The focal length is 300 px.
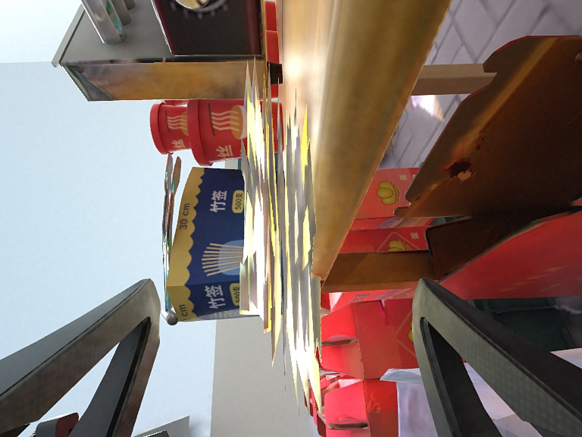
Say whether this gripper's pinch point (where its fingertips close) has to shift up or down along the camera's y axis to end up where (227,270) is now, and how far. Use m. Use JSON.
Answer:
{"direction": "down", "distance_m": 0.037}

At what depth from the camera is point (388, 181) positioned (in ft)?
2.481

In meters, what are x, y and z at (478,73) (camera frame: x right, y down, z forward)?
(0.426, -0.329, 0.682)

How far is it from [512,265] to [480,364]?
0.969ft

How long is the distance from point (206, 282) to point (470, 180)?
36.6 centimetres

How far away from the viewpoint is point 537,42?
0.239 m

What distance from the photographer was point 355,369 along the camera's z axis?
577 millimetres

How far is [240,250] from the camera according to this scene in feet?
1.236

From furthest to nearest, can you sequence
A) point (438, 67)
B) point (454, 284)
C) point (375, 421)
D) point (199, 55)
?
1. point (438, 67)
2. point (375, 421)
3. point (454, 284)
4. point (199, 55)

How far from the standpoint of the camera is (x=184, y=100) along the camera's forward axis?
2.041 feet

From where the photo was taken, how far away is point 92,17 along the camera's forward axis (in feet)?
0.931

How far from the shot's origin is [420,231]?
0.718m

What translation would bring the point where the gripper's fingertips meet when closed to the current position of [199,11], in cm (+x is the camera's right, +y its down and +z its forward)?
(-7.7, -20.5, 16.1)

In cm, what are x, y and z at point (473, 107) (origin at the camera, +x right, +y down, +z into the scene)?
(17.8, -10.9, 29.4)

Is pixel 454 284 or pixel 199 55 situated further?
pixel 454 284

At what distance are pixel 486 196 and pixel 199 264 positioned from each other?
41.6cm

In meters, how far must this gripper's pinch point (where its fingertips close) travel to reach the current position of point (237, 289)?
0.278

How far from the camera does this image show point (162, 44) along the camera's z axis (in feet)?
1.008

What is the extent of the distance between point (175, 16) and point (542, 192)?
1.715 feet

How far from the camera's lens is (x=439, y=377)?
0.086m

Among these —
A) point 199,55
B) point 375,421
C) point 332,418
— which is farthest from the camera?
point 332,418

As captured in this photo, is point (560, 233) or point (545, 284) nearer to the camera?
point (560, 233)

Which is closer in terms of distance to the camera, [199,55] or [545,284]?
[199,55]

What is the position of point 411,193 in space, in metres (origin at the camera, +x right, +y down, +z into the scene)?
(0.169, -0.036, 0.424)

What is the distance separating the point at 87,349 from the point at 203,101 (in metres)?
0.368

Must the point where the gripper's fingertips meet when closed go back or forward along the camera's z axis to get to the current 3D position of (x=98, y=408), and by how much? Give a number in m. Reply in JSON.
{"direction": "back", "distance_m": 0.020}

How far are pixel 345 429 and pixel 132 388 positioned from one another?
0.573m
